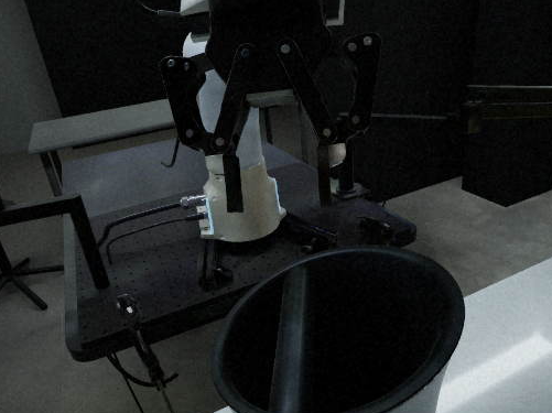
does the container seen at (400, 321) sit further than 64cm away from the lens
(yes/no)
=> no
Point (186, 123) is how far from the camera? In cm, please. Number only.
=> 26.6
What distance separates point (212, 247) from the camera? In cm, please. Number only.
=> 81.8
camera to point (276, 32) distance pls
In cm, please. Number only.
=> 26.1
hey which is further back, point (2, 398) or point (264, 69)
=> point (2, 398)
